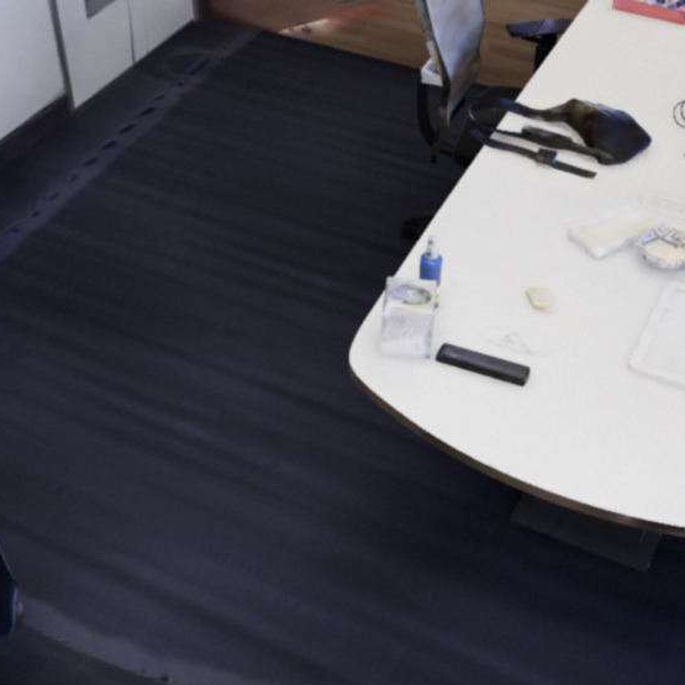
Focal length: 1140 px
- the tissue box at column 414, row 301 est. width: 0.11 m
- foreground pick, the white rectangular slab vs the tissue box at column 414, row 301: the tissue box
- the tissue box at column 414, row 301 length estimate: 0.17 m
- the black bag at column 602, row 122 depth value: 3.09 m
